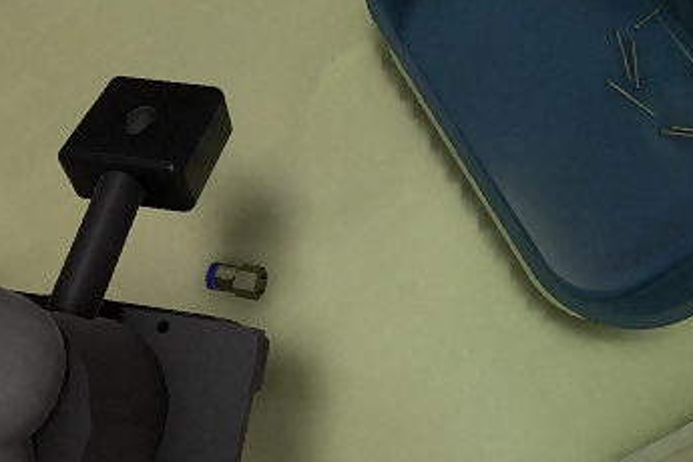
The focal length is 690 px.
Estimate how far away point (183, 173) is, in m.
0.213
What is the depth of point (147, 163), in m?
0.211
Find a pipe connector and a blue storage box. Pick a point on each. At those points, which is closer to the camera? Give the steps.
Pipe connector: at (254, 288), depth ≈ 35.8 cm
Blue storage box: at (475, 33), depth ≈ 40.5 cm
Comparison: 35.8 < 40.5
Closer: pipe connector
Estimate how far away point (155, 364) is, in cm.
20.6
